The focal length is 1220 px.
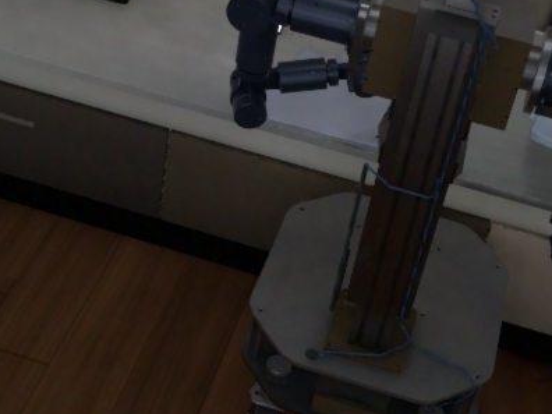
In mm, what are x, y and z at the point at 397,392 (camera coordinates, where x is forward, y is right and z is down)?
(2503, 247, 376)

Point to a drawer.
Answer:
(108, 156)

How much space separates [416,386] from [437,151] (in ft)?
1.839

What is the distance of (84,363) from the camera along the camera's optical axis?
297.9 centimetres

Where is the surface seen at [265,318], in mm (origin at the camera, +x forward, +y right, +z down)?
(2606, -23, 237)

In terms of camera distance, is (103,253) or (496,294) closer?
(496,294)

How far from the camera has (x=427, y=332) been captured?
264.6cm

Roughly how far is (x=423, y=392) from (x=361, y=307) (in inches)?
8.47

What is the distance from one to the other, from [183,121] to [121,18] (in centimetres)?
38.7

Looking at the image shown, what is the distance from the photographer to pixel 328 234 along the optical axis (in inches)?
111.89

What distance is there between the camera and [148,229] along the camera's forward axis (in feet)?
10.851

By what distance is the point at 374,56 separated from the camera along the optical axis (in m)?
2.368

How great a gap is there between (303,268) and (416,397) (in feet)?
1.357

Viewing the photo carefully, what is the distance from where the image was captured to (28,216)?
10.981 feet

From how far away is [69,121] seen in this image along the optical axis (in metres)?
3.149

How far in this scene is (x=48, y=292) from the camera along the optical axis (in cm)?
314.1

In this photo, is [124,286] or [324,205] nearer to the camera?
[324,205]
